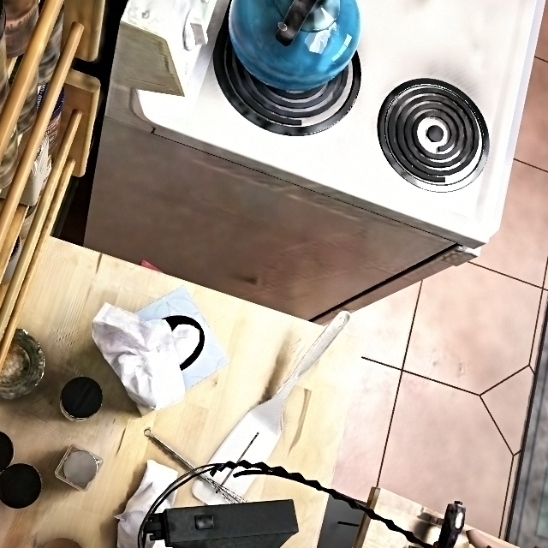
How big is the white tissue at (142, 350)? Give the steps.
Real size ≈ 13.6 cm
Edge pixels: (115, 306), (175, 404)
Size in the image = √((175 - 115)² + (404 - 306)²) = 115 px
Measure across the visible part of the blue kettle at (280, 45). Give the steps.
Real size ≈ 18.3 cm
Edge pixels: (232, 45), (357, 45)
Size in the image = 357 - 232 = 125 px
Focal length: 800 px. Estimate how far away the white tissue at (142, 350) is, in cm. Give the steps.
Distance = focal length · real size / size in the image = 800 · 13.6 / 115 = 94.6 cm
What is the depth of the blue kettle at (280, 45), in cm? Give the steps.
Distance = focal length · real size / size in the image = 800 · 18.3 / 125 = 117.1 cm
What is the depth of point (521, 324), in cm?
228.1
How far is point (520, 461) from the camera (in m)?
2.172
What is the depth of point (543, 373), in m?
2.246
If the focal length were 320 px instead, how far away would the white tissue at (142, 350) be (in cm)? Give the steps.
Distance = focal length · real size / size in the image = 320 · 13.6 / 115 = 37.8 cm
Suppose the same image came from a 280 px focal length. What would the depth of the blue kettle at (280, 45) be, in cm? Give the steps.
Distance = focal length · real size / size in the image = 280 · 18.3 / 125 = 41.0 cm
